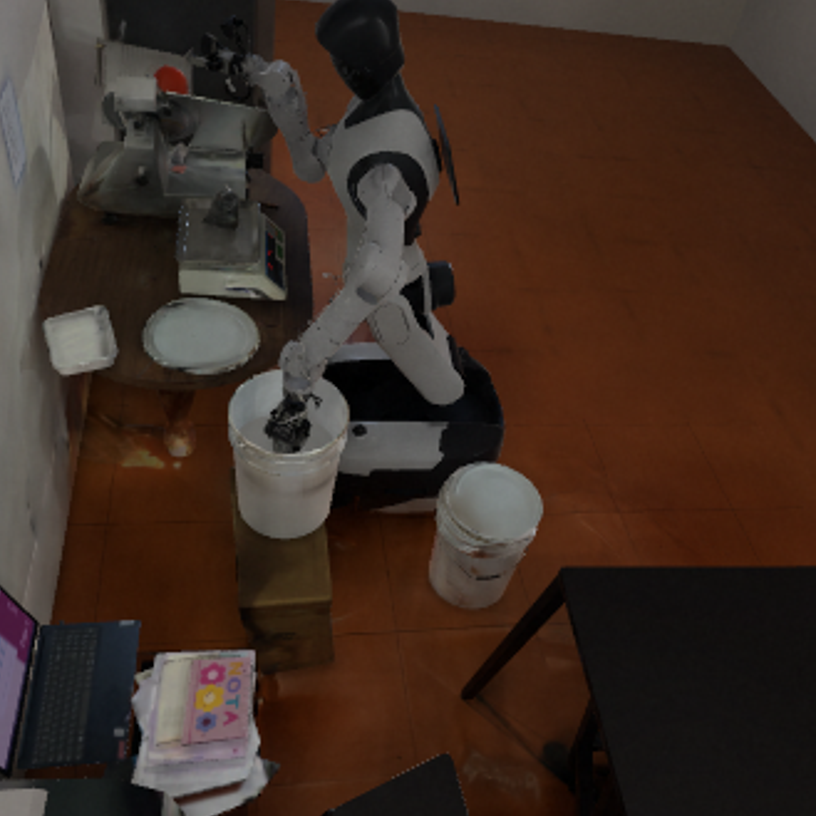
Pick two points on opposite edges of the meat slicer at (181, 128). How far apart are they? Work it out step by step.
Physical span ≈ 55.1 cm
Endpoints: (170, 217), (192, 47)
Span in the image = sqrt((192 - 170)^2 + (217 - 47)^2) = 171 px
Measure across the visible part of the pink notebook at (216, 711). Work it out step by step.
Physical span ≈ 18.9 cm
Endpoints: (215, 741), (219, 660)
Span in the image = sqrt((219 - 215)^2 + (741 - 660)^2) = 81 px
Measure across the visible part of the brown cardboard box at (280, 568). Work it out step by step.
Physical span ≈ 25.0 cm
Endpoints: (235, 571), (329, 565)
Span in the image = sqrt((329 - 235)^2 + (571 - 565)^2) = 94 px
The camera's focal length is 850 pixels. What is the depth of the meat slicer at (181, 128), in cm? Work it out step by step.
Distance = focal length * physical span / span in the image = 850 * 55.1 / 171 = 273.9 cm
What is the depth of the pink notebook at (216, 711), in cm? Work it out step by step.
Distance = focal length * physical span / span in the image = 850 * 18.9 / 81 = 198.3 cm
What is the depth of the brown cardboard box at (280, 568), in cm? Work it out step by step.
Distance = focal length * physical span / span in the image = 850 * 25.0 / 94 = 226.1 cm
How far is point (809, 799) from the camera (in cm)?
167.9
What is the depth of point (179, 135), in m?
2.681
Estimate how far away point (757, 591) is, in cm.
203.0
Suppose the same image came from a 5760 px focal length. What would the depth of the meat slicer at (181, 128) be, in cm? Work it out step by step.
Distance = focal length * physical span / span in the image = 5760 * 55.1 / 171 = 1856.0 cm
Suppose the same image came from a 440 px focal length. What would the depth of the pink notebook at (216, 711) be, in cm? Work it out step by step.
Distance = focal length * physical span / span in the image = 440 * 18.9 / 81 = 102.7 cm
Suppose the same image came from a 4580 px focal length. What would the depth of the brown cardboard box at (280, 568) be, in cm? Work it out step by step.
Distance = focal length * physical span / span in the image = 4580 * 25.0 / 94 = 1218.1 cm
